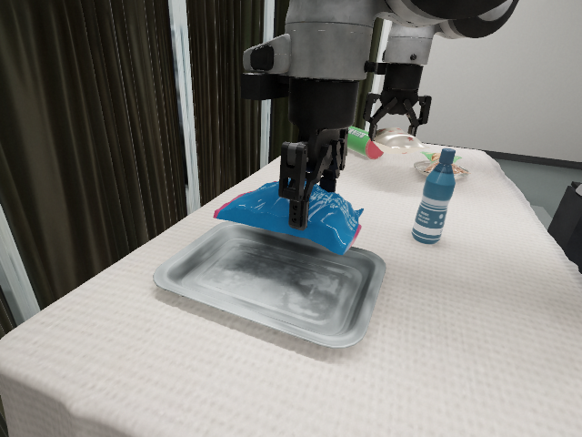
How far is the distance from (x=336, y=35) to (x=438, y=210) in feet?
1.052

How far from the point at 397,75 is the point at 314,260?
1.464ft

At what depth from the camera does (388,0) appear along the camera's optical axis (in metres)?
0.288

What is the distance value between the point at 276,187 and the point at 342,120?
5.00 inches

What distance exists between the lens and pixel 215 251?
0.477m

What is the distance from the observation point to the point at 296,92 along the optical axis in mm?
331

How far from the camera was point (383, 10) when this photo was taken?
0.982 feet

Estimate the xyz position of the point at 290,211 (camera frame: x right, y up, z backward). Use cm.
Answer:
(-0.1, 0.8, -36.6)

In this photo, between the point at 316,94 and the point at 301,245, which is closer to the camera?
the point at 316,94

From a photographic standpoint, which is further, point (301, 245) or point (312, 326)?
point (301, 245)

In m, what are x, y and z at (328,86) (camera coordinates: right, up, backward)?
(0.037, 0.129, -0.314)

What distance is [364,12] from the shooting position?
292 mm

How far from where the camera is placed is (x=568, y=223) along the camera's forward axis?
79.5 centimetres

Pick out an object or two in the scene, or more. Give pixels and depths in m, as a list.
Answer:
- silver snack bag (387, 137): 0.693 m
- blue snack bag (265, 208): 0.396 m
- blue bottle (429, 207): 0.503 m

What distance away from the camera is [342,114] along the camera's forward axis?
33.0 cm

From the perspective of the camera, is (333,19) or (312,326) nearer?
(333,19)

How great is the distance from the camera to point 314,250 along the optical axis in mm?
478
